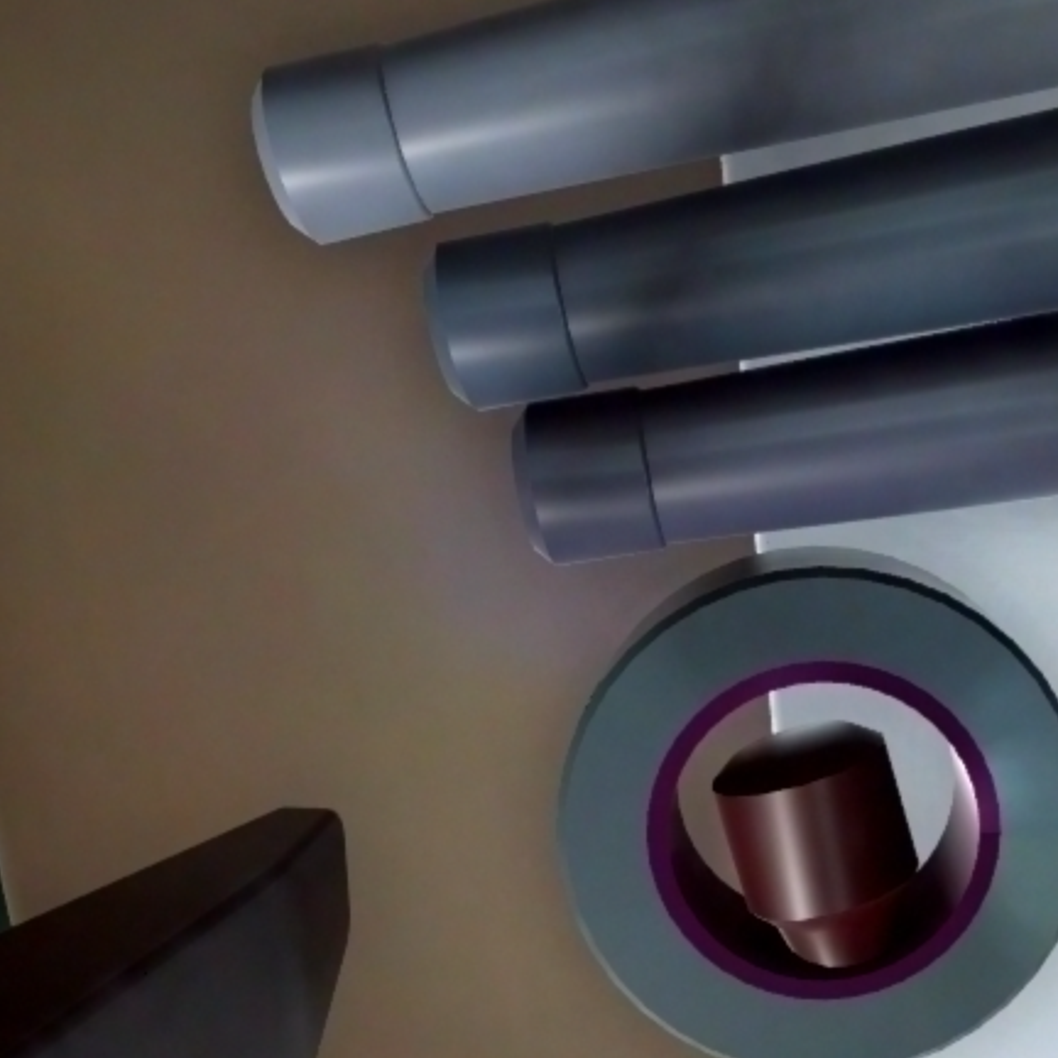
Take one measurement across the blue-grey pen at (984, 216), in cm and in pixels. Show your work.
Physical size ≈ 1.5 cm
Edge pixels: (967, 127), (1005, 318)
Size in pixels = √((1005 − 967)² + (318 − 127)²) = 195 px
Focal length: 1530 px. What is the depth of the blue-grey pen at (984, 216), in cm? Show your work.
Depth = focal length × physical size ÷ size in pixels = 1530 × 1.5 ÷ 195 = 11.8 cm
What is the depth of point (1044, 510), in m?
0.136
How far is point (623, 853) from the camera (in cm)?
12.6
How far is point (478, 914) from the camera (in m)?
0.152
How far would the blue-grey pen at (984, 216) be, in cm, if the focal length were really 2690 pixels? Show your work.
Depth = focal length × physical size ÷ size in pixels = 2690 × 1.5 ÷ 195 = 20.7 cm
